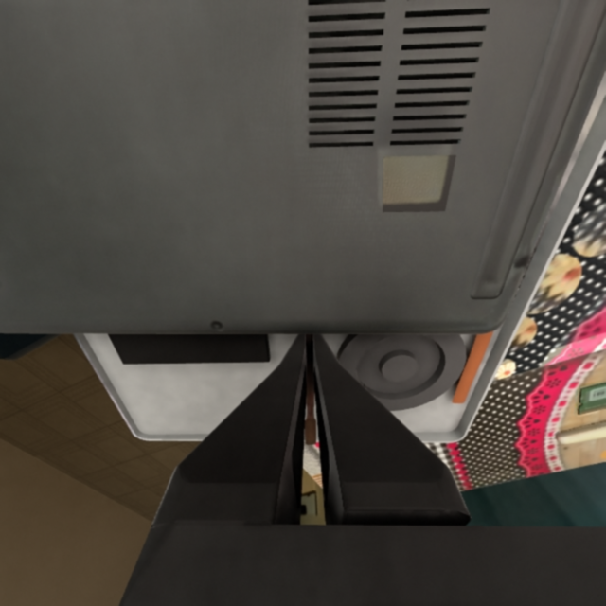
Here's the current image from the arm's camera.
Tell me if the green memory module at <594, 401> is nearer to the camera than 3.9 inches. no
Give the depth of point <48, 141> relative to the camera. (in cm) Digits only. 7.4
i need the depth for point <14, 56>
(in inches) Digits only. 2.6
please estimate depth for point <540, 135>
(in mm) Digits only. 69
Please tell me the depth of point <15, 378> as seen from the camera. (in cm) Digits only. 121.0
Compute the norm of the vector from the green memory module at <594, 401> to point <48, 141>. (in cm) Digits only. 32.8
